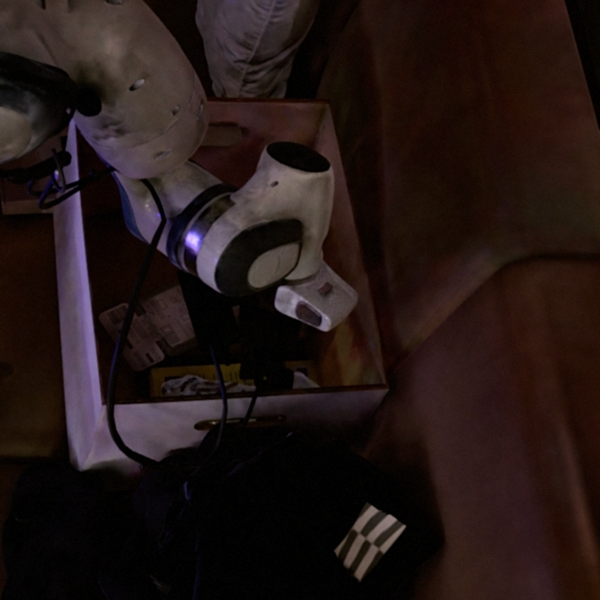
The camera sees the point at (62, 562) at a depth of 4.5 feet.
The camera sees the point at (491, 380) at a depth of 4.2 feet.
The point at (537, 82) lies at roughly 4.9 feet from the camera.
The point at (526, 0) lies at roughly 5.1 feet from the camera.
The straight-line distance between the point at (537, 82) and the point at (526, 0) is 0.5 feet.
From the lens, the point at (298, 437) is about 4.3 feet away.
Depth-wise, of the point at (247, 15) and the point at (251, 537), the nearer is the point at (251, 537).
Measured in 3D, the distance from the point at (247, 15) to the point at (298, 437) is 2.4 feet.
